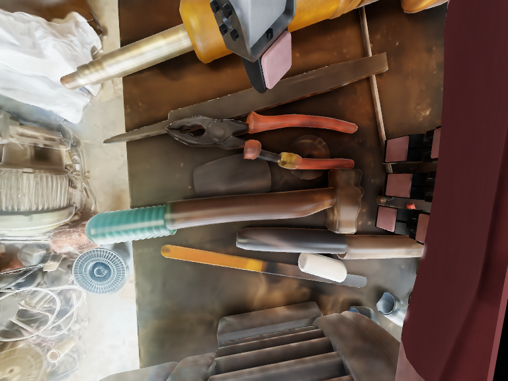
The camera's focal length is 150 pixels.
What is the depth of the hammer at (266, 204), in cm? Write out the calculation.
Physical size ≈ 27.5 cm
Edge pixels: (103, 211), (360, 200)
Size in the image = sqrt((360 - 103)^2 + (211 - 200)^2) = 257 px
Depth = focal length * physical size / size in the image = 150 * 27.5 / 257 = 16.1 cm
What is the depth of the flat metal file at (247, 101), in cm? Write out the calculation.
Physical size ≈ 32.9 cm
Edge pixels: (103, 143), (387, 61)
Size in the image = sqrt((387 - 103)^2 + (143 - 61)^2) = 296 px
Depth = focal length * physical size / size in the image = 150 * 32.9 / 296 = 16.7 cm
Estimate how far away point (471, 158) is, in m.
0.018
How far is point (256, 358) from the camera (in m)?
0.126
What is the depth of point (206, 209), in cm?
15.5
